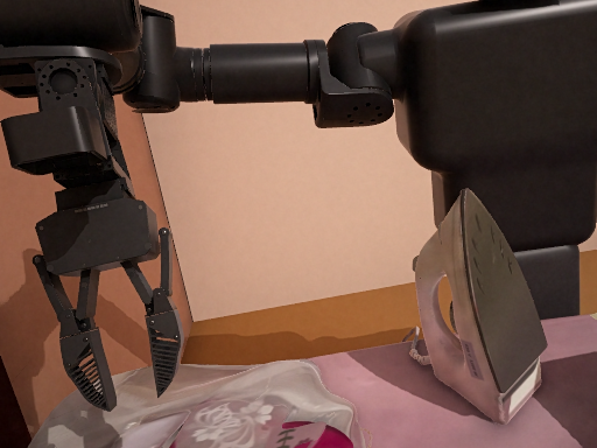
the clothes iron at 486,299 distance to camera	529 millimetres
distance the clothes iron at 486,299 to the point at 141,373	487 millimetres
the point at 156,58 to the point at 279,78 dist	167 millimetres
the point at 279,78 distance from lens	707 millimetres
depth reading for the point at 440,344	617 millimetres
nearer the camera, the point at 141,373 or the point at 239,418	The point at 239,418
spatial distance the point at 239,418 to the point at 553,0	649 millimetres
